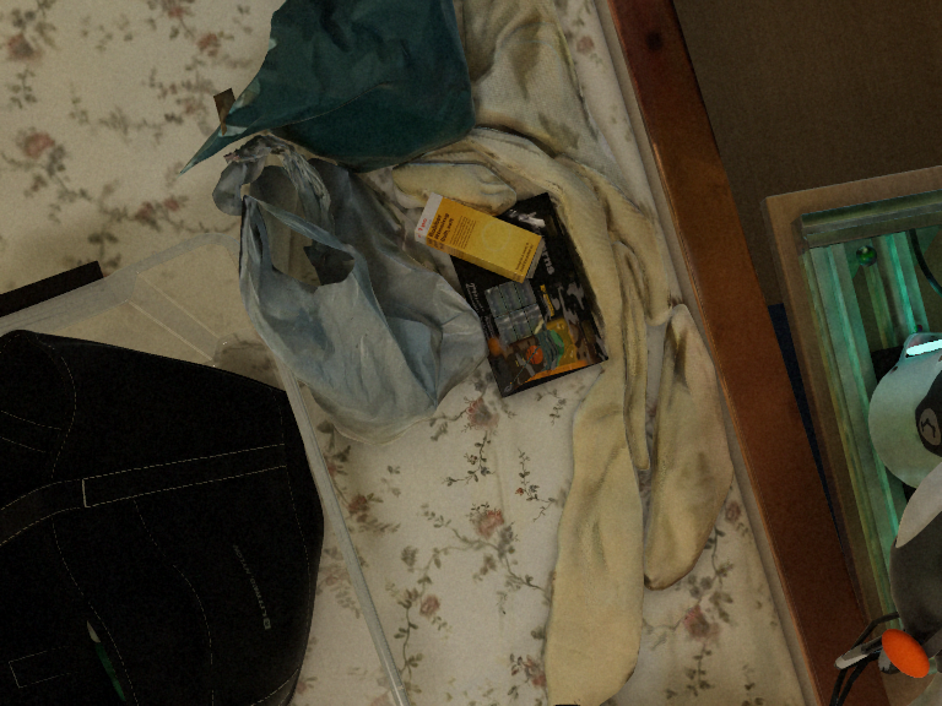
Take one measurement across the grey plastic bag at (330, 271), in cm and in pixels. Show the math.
Actual size ≈ 32.0 cm
Opposite edges: (241, 145), (432, 416)
Apparent size = √((432 - 241)² + (416 - 145)²) = 332 px
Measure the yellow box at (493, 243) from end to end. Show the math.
Actual size ≈ 13.4 cm
Opposite edges: (422, 215), (538, 262)
Apparent size = √((538 - 422)² + (262 - 215)²) = 125 px
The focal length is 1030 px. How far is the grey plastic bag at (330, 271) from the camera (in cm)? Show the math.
Distance = focal length · actual size / apparent size = 1030 · 32.0 / 332 = 99.3 cm
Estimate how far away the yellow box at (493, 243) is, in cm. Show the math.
Distance = focal length · actual size / apparent size = 1030 · 13.4 / 125 = 110.4 cm
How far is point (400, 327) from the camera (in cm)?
104.8
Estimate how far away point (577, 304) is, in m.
1.133
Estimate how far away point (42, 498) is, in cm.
85.3
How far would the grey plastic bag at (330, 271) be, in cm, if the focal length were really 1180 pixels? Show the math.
Distance = focal length · actual size / apparent size = 1180 · 32.0 / 332 = 113.7 cm
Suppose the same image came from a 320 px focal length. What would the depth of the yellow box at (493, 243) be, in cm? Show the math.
Distance = focal length · actual size / apparent size = 320 · 13.4 / 125 = 34.3 cm
